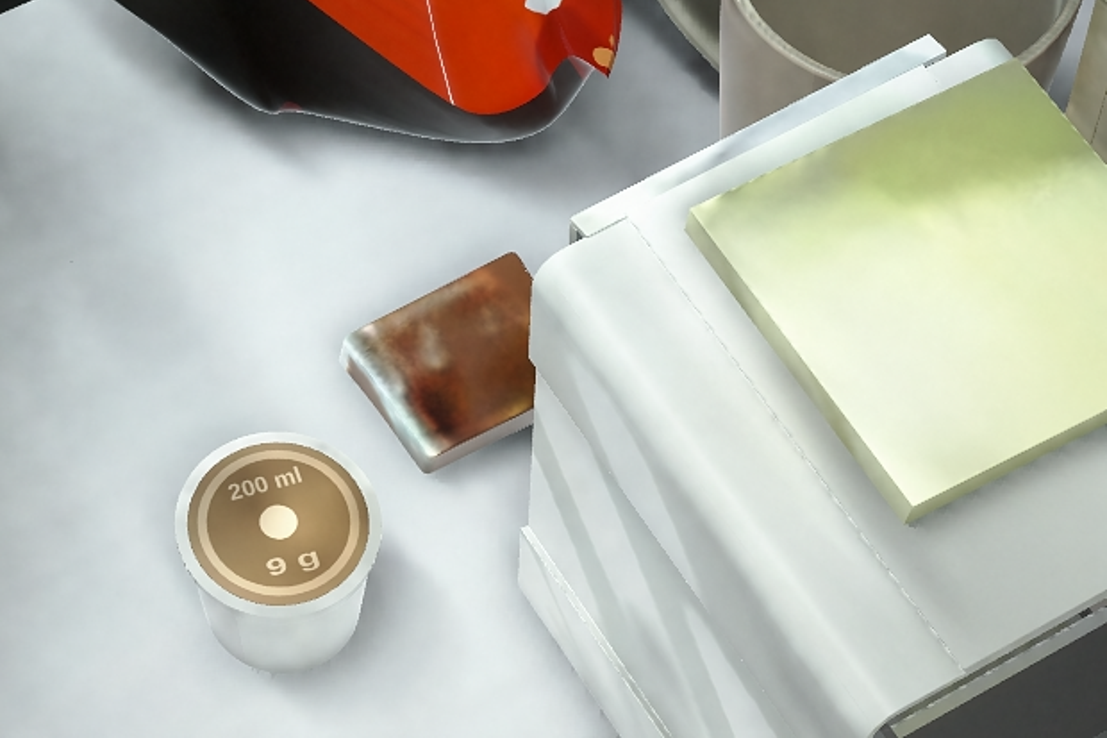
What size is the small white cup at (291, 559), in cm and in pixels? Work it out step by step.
Physical size ≈ 5.6 cm
Endpoints: (242, 438), (332, 657)
Size in the image = √((332 - 242)² + (657 - 438)²) = 237 px
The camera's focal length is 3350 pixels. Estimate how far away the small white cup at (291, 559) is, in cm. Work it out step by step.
Depth = focal length · physical size / size in the image = 3350 · 5.6 / 237 = 79.2 cm
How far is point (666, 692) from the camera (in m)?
0.717
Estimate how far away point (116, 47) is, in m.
0.866
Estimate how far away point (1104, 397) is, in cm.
63.6
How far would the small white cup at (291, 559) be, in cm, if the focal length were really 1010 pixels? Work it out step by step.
Depth = focal length · physical size / size in the image = 1010 · 5.6 / 237 = 23.9 cm
